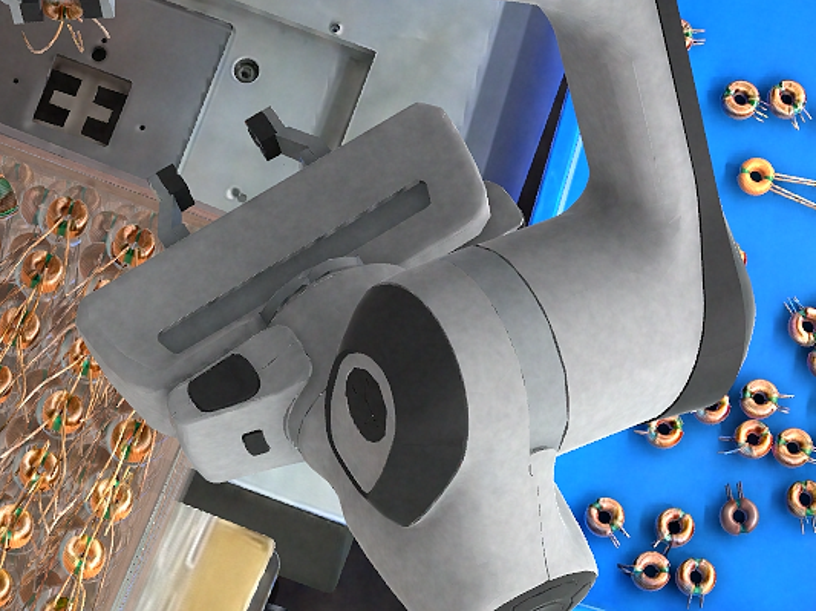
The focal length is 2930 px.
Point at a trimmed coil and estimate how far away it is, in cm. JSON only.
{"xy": [806, 450], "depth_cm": 164.9}
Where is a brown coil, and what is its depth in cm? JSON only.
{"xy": [738, 529], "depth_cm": 163.9}
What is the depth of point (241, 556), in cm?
160.8
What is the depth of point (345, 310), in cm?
130.0
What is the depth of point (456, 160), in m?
1.358
